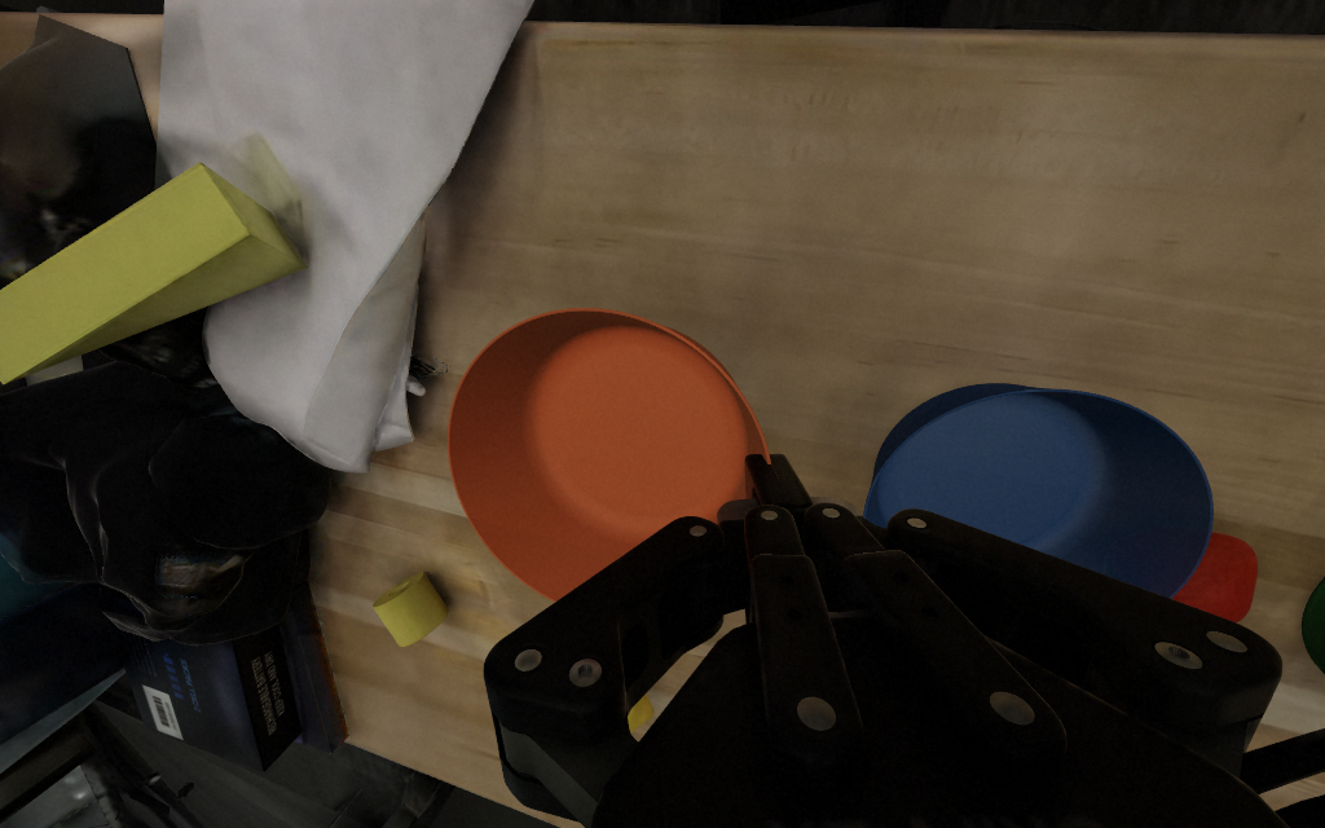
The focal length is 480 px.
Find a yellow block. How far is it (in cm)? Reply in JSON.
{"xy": [163, 243], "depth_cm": 22.8}
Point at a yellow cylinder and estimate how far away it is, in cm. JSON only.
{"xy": [408, 622], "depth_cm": 33.7}
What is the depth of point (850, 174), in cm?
21.2
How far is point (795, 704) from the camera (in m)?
0.064
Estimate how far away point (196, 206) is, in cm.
22.4
